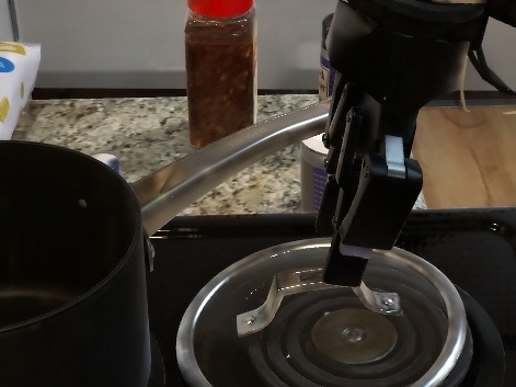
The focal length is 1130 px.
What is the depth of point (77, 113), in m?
1.03
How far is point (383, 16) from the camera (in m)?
0.54
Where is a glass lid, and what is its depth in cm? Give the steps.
Pixel: (356, 359)
Edge pixels: (177, 336), (465, 336)
Apparent size = 465 − 177 = 288 px
Actual size ≈ 17.6 cm
Distance from the camera = focal length × actual size ÷ apparent size = 1130 × 17.6 ÷ 288 = 69.1 cm
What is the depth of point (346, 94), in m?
0.61
